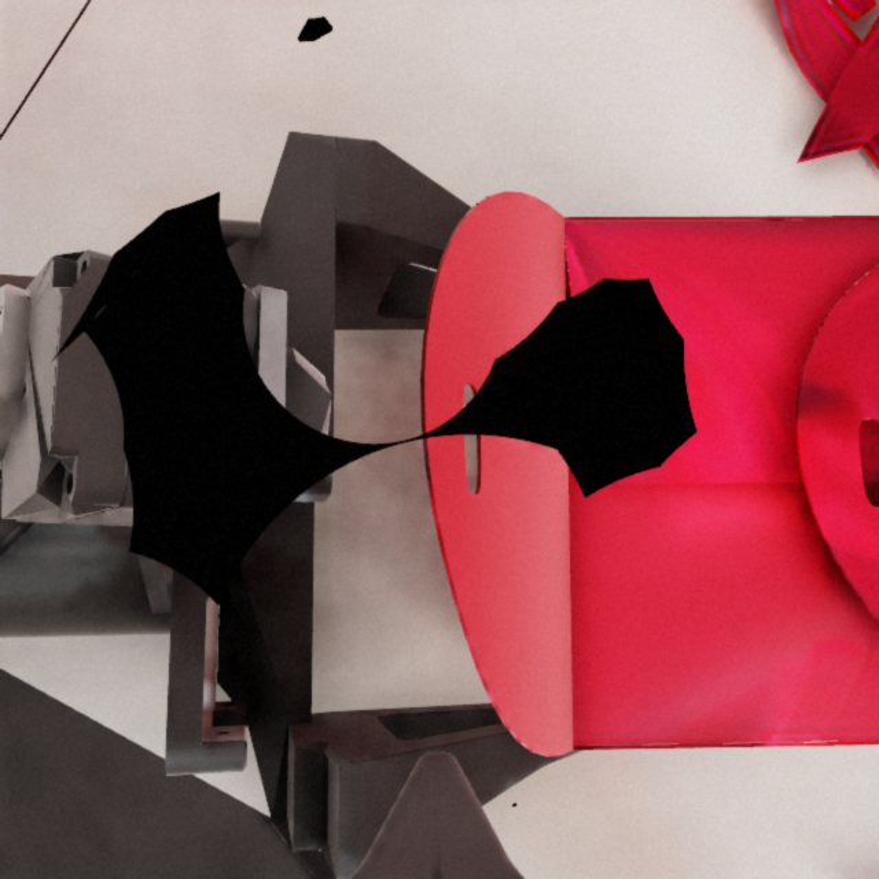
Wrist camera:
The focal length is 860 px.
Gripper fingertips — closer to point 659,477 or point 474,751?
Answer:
Weighing point 659,477 against point 474,751, the one closer to the hand is point 474,751.
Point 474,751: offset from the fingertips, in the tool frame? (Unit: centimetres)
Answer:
The fingertips will meet point 474,751 after a gripper-frame move of 0.7 cm to the right, 2.2 cm down and 3.4 cm forward.
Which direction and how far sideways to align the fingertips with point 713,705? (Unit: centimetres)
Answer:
Laterally, point 713,705 lies away from the gripper tips by 4.6 cm to the right.
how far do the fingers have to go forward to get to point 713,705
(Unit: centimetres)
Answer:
Projected onto the approach axis, the distance from the fingertips to point 713,705 comes to 2.3 cm.
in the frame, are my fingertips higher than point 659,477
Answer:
No.
